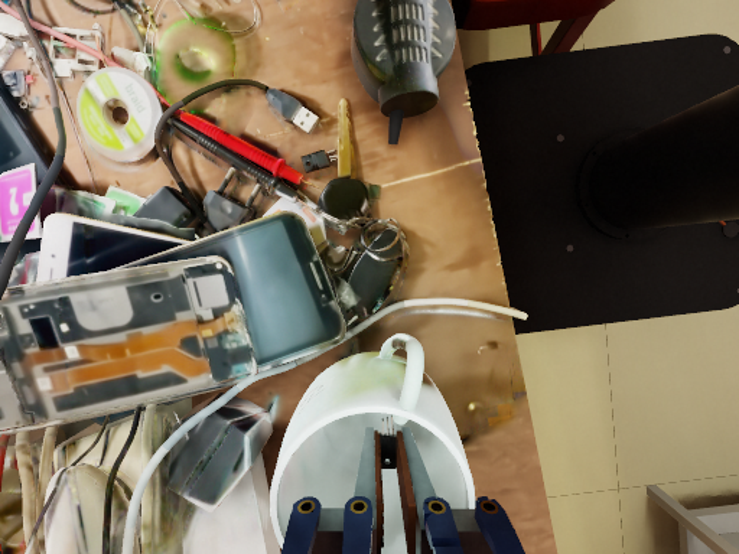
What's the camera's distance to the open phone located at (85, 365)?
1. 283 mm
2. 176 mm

2

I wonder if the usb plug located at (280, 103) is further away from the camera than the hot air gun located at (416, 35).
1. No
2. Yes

2

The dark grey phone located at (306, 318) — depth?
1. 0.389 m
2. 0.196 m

2

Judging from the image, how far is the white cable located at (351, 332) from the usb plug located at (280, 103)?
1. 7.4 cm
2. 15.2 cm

2

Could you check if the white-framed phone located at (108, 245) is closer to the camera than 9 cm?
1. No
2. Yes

1

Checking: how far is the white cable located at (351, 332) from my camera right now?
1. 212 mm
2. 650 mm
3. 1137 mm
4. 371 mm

1

